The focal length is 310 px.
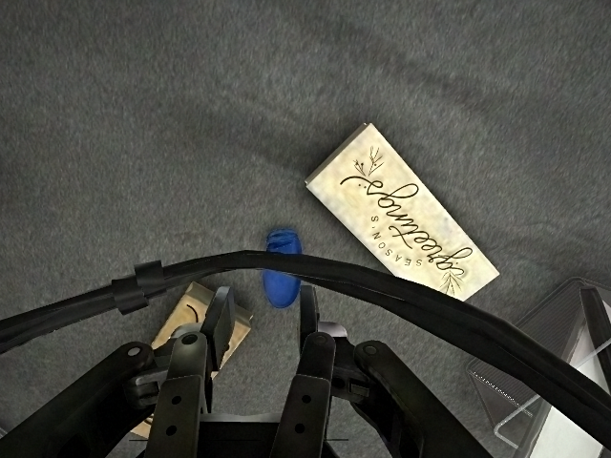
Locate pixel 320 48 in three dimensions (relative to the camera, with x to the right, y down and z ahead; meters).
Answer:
(0.008, -0.107, 0.182)

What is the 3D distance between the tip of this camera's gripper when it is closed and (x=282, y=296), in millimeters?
68

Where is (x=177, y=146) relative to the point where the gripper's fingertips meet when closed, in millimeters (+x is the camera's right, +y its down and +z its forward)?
(-61, -92, 30)

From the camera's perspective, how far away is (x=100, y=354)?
24.4 centimetres

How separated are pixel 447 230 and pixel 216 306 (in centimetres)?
14.5

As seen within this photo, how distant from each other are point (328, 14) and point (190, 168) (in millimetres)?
122

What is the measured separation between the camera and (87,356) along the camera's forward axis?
0.803 feet

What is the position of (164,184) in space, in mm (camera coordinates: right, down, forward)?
(-94, -29, 201)

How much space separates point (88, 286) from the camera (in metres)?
0.224

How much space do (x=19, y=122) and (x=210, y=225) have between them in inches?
5.08

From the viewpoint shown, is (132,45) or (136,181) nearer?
(132,45)

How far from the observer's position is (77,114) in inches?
7.25

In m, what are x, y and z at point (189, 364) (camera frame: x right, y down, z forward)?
(-0.040, 0.046, 0.105)

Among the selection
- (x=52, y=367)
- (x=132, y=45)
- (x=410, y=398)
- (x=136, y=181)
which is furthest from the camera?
(x=52, y=367)

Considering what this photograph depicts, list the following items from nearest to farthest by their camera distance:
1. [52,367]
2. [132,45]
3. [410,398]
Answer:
[410,398]
[132,45]
[52,367]

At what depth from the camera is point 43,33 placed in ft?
0.555

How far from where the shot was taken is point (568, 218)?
0.745ft

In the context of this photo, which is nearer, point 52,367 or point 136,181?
point 136,181

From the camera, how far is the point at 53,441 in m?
0.082

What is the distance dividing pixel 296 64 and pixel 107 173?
139 mm

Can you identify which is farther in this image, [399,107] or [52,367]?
[52,367]

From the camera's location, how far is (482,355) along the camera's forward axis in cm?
5.4

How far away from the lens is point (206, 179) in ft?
0.663

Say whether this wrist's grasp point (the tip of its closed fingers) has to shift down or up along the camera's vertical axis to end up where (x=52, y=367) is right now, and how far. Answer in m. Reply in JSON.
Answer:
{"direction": "down", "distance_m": 0.075}

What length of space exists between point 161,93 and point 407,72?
0.148 meters

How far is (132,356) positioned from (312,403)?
67 millimetres

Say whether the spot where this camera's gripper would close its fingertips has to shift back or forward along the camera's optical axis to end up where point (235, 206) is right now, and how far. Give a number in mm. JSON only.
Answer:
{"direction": "forward", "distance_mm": 45}
